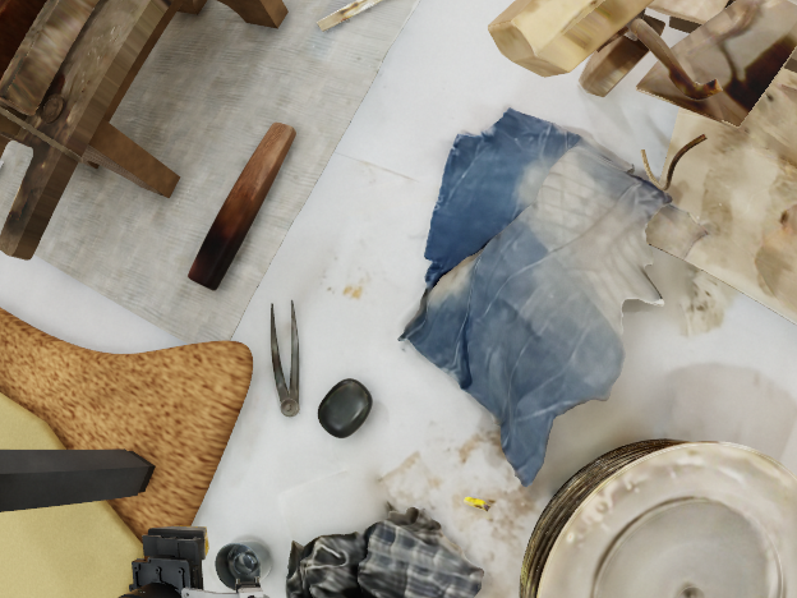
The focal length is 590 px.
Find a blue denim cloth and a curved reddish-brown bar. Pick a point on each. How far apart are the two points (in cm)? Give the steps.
Blue denim cloth: pixel (503, 216), depth ≈ 66.2 cm
Curved reddish-brown bar: pixel (239, 215), depth ≈ 71.5 cm
Difference in the image plane ≈ 31.7 cm
Depth difference = 71.5 − 66.2 = 5.3 cm
Total distance = √(difference in the image plane² + depth difference²) = √(31.7² + 5.3²) = 32.1 cm
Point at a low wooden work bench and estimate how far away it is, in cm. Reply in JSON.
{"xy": [75, 4], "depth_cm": 53.0}
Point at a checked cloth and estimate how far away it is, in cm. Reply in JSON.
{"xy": [326, 579], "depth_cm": 59.8}
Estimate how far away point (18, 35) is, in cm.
56.9
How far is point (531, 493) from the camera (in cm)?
60.4
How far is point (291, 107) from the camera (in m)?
0.77
